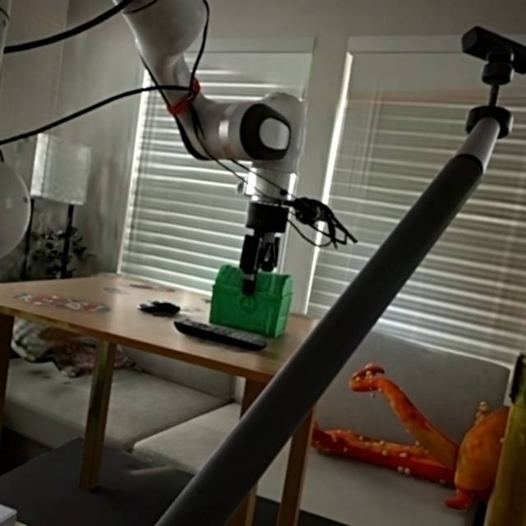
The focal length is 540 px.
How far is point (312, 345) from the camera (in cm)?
33.5
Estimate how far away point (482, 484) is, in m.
1.57
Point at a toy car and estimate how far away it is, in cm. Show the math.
Position in the image: (147, 307)
Opposite edges: (138, 306), (179, 307)
Size in the image = sqrt((179 - 138)**2 + (307 - 306)**2) = 41 px
Real size ~ 7.6 cm
Depth = focal length * real size / size in the image = 540 * 7.6 / 41 = 100.1 cm
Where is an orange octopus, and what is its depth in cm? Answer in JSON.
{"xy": [479, 475], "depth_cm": 155.9}
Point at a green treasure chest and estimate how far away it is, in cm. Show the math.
Position in the image: (271, 321)
Opposite edges: (212, 291), (290, 308)
Size in the image = sqrt((290 - 212)**2 + (308 - 291)**2) = 80 px
Real size ~ 14.6 cm
Depth = focal length * real size / size in the image = 540 * 14.6 / 80 = 98.5 cm
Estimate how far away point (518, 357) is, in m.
1.03
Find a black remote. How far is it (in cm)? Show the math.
Position in the image: (249, 342)
Opposite edges: (173, 323), (266, 346)
Size in the image = sqrt((266 - 173)**2 + (346 - 323)**2) = 96 px
Real size ~ 15.3 cm
Depth = focal length * real size / size in the image = 540 * 15.3 / 96 = 86.1 cm
